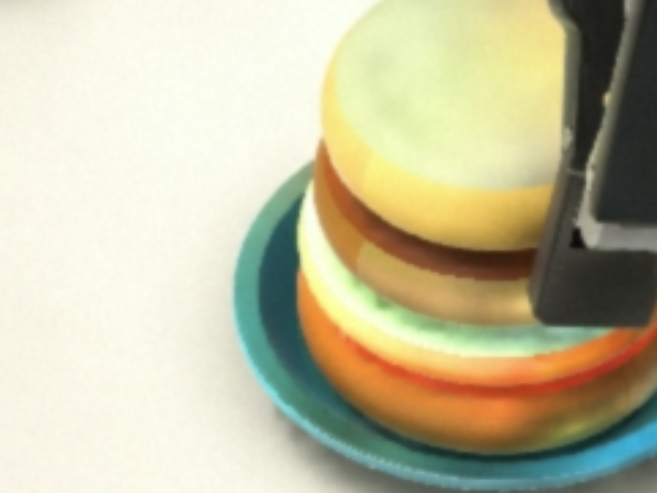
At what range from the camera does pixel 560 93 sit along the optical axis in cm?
109.5

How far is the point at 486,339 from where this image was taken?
1.102 metres

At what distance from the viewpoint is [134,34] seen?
1209 mm

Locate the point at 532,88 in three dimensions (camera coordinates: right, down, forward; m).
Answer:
(0.036, -0.028, 1.096)

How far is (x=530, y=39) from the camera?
1105mm

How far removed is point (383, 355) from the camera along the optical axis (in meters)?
1.107

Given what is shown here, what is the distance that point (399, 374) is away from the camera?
1.112 meters

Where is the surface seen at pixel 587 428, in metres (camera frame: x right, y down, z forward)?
(0.046, 0.032, 1.115)

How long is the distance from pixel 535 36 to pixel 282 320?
7.5 cm

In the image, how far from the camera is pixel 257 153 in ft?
3.887

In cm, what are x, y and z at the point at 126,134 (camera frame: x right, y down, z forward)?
(-3.8, -2.1, 118.9)

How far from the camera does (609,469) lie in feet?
3.625

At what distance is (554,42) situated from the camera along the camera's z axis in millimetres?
1105

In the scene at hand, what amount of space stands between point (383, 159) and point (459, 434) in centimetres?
5.5
